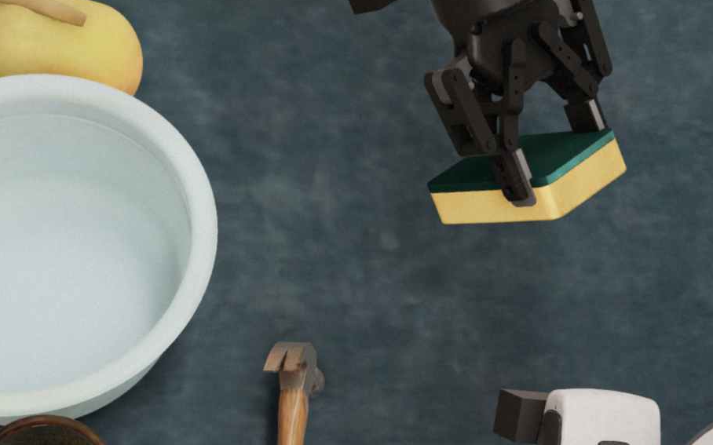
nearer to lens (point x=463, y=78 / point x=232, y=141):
Point x=463, y=78
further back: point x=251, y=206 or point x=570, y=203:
Point x=251, y=206
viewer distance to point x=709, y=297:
5.8 feet
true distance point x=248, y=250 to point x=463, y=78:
1.0 feet
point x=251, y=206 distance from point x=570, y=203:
1.1 feet
